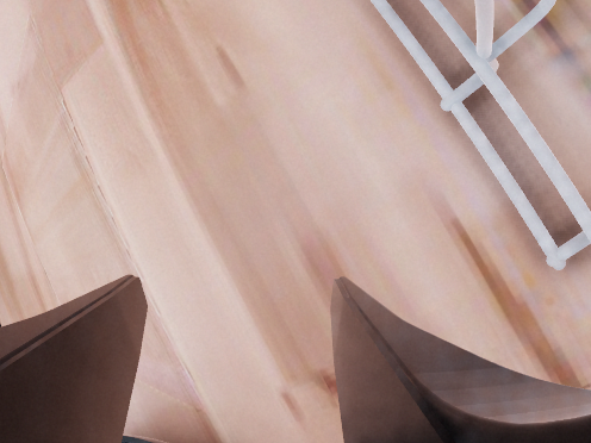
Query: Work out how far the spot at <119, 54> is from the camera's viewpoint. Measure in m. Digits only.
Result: 0.300
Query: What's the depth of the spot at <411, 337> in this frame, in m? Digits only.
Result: 0.077
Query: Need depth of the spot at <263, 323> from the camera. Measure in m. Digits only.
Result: 0.265
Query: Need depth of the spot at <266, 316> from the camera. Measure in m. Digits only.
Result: 0.264
